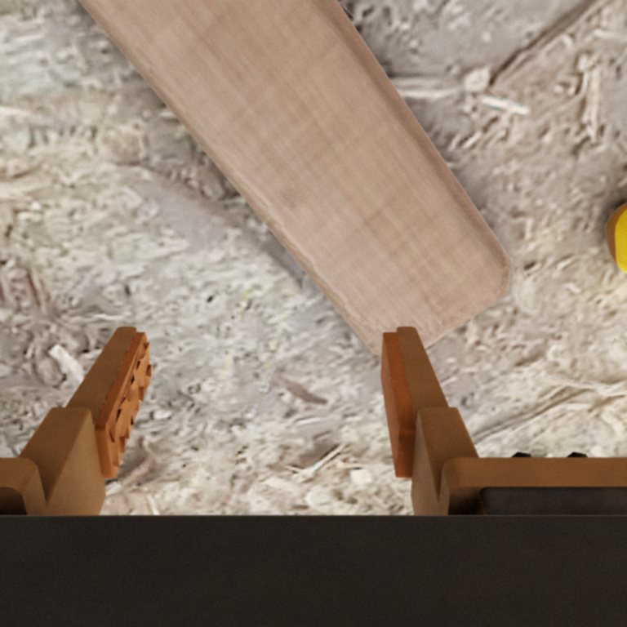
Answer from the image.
### I need to know which of the wood shavings located at (287, 486) and point (122, 92) is farther from the camera.
A: the wood shavings located at (287, 486)
B: point (122, 92)
A

### I need to know which of point (298, 284) and point (258, 160) is farther from the camera.
A: point (258, 160)
B: point (298, 284)
B

### I need to know which of point (611, 591) and the brown wood strip located at (256, 73) is farther from the camera.
A: the brown wood strip located at (256, 73)
B: point (611, 591)
A

### I need to know which of point (77, 108) and point (516, 386) is farther from the camera.
A: point (516, 386)
B: point (77, 108)
A

### How far are the wood shavings located at (287, 486) and the brown wood strip located at (256, 73) from each other?
A: 8.3 cm
B: 14.1 cm
B

